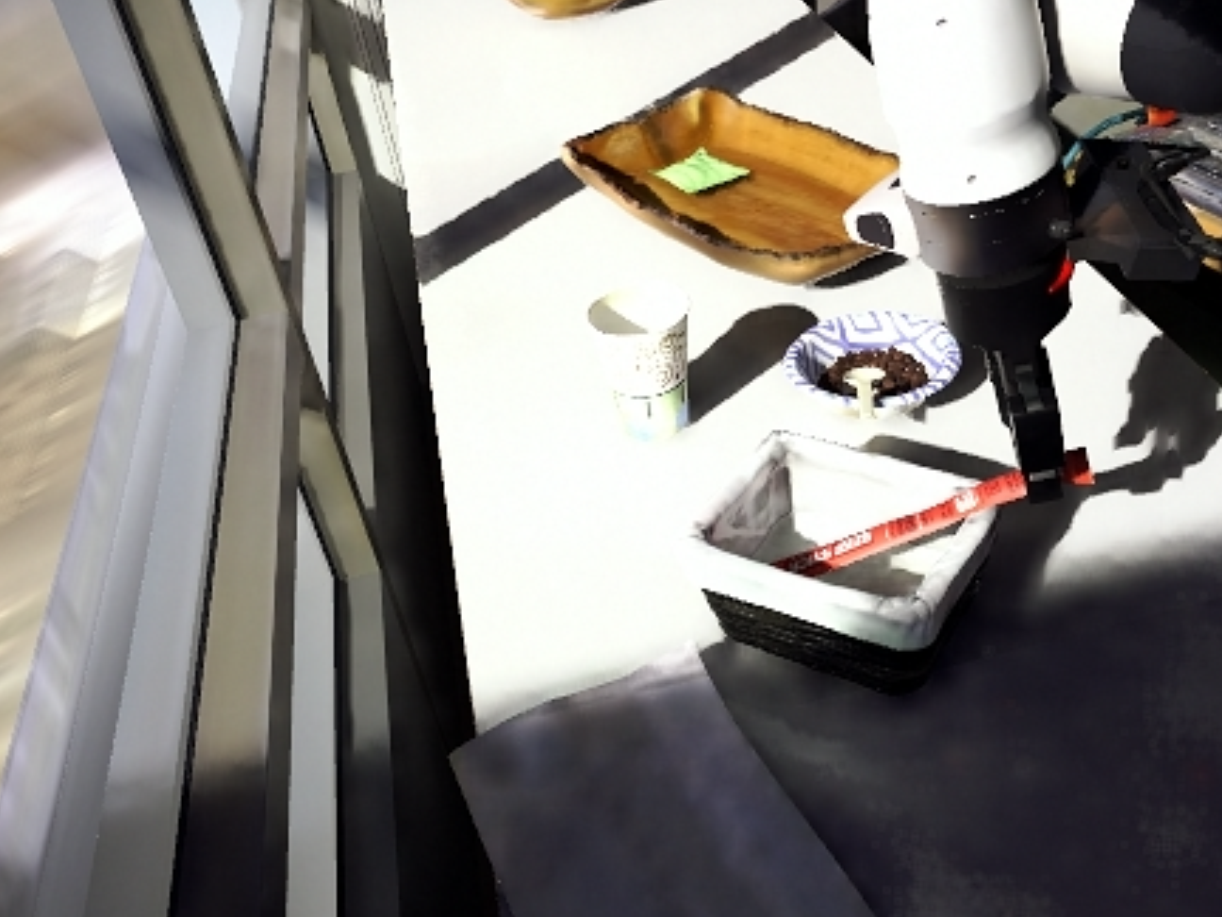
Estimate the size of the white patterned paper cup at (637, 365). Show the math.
True size ≈ 13.5 cm
Edge pixels: (637, 280), (637, 437)
Size in the image = 437 - 280 = 157 px
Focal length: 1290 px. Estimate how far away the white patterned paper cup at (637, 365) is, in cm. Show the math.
Distance = focal length * true size / size in the image = 1290 * 13.5 / 157 = 110.9 cm
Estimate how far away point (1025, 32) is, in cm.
64.3
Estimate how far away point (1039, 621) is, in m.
0.887
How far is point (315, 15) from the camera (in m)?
2.321
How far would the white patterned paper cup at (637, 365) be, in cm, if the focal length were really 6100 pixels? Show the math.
Distance = focal length * true size / size in the image = 6100 * 13.5 / 157 = 524.5 cm
